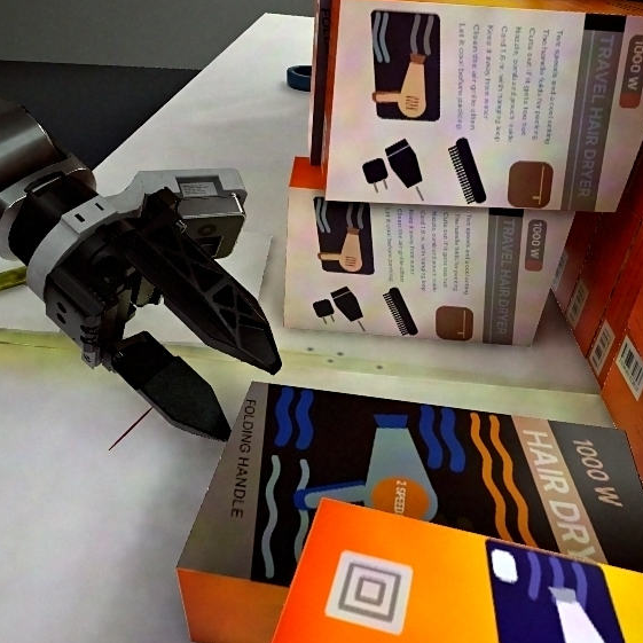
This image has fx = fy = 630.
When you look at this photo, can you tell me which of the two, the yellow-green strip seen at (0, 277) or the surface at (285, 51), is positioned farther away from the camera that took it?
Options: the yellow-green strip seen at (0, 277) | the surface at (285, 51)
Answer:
the surface at (285, 51)
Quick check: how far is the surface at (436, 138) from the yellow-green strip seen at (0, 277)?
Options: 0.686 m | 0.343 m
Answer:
0.343 m
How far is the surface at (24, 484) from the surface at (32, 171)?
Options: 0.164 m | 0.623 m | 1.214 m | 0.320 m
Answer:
0.164 m
